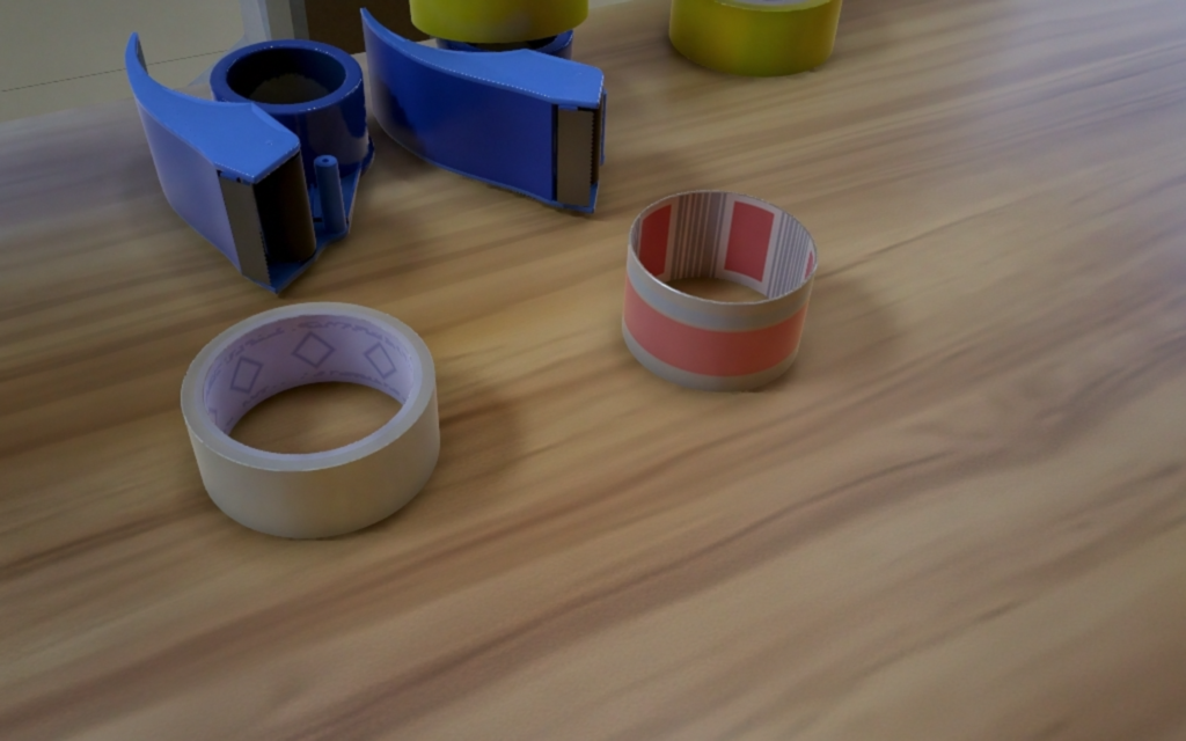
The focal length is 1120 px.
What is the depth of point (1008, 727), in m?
0.357
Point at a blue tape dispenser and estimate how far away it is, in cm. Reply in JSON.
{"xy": [483, 111], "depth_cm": 53.6}
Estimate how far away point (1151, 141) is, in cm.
62.8
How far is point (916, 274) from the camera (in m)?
0.529
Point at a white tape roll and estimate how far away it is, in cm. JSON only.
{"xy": [257, 364], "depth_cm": 43.7}
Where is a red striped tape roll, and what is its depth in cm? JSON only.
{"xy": [734, 249], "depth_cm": 50.7}
